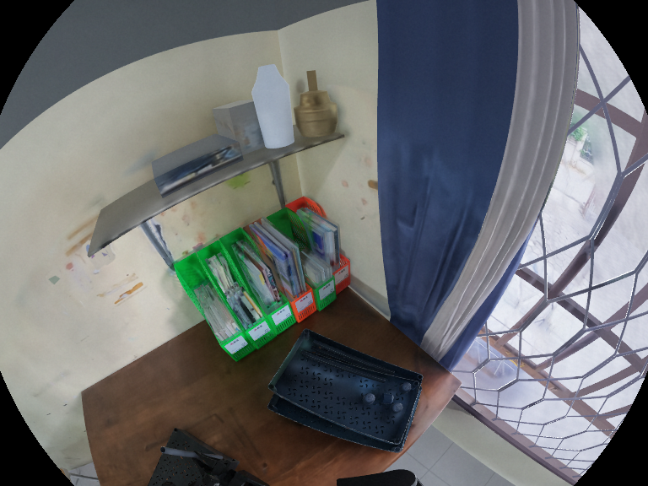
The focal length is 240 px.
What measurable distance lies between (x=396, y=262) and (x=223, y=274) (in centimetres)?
58.8

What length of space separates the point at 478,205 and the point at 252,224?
2.428ft

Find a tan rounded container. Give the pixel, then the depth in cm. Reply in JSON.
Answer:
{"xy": [312, 109], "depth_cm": 54.1}

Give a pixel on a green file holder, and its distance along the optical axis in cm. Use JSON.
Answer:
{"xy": [278, 321], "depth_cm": 83.7}

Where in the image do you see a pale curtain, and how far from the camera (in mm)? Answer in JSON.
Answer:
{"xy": [548, 108], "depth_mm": 177}

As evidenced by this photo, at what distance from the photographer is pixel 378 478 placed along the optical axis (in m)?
0.32

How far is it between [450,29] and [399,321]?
0.86 m

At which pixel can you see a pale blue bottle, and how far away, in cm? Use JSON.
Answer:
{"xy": [277, 122], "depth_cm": 51.6}

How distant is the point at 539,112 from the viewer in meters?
0.18

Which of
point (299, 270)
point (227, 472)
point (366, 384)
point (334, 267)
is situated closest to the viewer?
point (227, 472)

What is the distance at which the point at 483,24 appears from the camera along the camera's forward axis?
161mm

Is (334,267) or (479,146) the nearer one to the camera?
(479,146)

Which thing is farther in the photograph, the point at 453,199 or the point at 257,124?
the point at 257,124

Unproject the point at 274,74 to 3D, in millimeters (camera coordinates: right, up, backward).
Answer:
(-114, 390, -454)

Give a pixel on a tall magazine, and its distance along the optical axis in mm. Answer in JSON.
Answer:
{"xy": [265, 241], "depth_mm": 775}

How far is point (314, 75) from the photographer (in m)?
0.52

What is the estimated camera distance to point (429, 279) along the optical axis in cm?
49.3

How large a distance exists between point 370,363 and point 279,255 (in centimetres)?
43.7

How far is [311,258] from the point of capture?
917 mm

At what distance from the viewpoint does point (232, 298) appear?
838 mm

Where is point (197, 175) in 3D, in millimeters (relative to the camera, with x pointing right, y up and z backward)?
(-279, 150, -467)

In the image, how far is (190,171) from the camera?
451 mm
